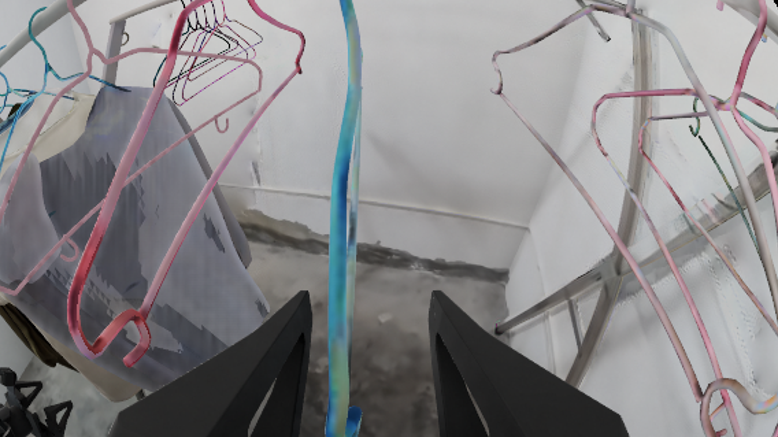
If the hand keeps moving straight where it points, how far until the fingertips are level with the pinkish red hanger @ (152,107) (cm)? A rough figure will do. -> 5 cm forward.
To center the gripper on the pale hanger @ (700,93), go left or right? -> Right, judging by the image.
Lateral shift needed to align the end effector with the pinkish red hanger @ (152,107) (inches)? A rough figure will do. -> Roughly 4 in to the left for the pinkish red hanger @ (152,107).
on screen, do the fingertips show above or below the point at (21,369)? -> In the photo, the fingertips are above the point at (21,369).
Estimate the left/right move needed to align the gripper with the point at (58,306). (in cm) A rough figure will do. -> Something like 33 cm to the left.
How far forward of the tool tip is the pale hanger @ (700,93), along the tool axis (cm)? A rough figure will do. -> Something like 1 cm.
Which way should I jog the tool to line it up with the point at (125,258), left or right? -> The point at (125,258)? left.
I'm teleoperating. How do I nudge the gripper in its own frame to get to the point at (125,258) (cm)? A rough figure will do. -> The TCP reaches the point at (125,258) after a tool-frame translation of 30 cm to the left, 12 cm down and 17 cm forward.
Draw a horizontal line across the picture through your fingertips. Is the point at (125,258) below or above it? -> The point at (125,258) appears above the fingertips in the picture.
